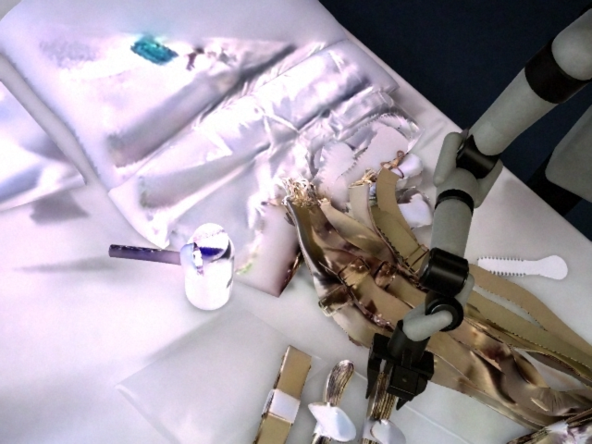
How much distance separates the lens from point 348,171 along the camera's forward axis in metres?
1.364

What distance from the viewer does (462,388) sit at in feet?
4.019

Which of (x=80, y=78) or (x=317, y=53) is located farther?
(x=317, y=53)

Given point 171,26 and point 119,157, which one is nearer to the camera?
point 119,157

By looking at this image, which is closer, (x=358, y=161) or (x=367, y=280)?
(x=367, y=280)

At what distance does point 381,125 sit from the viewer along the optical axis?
1432mm

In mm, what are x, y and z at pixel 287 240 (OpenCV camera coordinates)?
(-16, 32, 1274)

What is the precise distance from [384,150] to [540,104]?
356mm

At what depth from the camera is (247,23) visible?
4.569 ft

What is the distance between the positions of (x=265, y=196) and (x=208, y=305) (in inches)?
9.00

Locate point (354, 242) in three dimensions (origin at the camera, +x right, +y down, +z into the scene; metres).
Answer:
(0.106, 0.037, 1.279)

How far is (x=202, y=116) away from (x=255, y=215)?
0.214 m

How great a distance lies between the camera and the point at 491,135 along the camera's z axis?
1197 mm

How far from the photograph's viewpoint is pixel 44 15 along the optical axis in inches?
52.88

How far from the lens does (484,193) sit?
123.3 cm

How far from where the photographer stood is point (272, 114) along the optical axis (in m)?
1.347

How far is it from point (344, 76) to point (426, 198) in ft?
0.974
